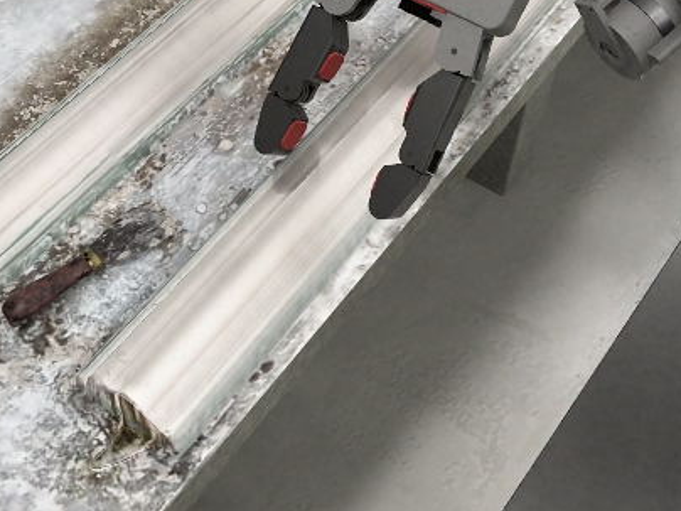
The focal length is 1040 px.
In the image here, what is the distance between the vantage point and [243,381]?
3.164ft

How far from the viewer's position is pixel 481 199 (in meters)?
2.207

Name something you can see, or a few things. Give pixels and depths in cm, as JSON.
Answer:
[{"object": "white molding", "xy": [145, 358], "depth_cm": 94.4}, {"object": "scraper", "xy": [113, 240], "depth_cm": 104.5}]

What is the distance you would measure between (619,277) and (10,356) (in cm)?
142.5

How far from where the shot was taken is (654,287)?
1.506 feet

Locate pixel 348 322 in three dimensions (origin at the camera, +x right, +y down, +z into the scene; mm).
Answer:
(14, 130, 2011)

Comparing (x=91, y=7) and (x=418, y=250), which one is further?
(x=418, y=250)

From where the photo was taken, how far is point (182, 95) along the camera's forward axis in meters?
1.162

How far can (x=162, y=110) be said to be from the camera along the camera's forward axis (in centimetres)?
114.6

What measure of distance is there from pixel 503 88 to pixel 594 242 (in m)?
1.016

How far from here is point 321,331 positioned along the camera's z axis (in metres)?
1.017

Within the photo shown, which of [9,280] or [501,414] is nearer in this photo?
[9,280]

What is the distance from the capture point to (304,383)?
6.325 ft

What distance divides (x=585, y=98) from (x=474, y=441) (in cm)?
91.7

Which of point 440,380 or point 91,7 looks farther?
point 440,380

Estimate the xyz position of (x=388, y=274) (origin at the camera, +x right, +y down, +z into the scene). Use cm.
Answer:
(9.5, 3.7, 208.4)

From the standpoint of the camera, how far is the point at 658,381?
0.431 metres

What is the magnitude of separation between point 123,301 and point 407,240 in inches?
12.14
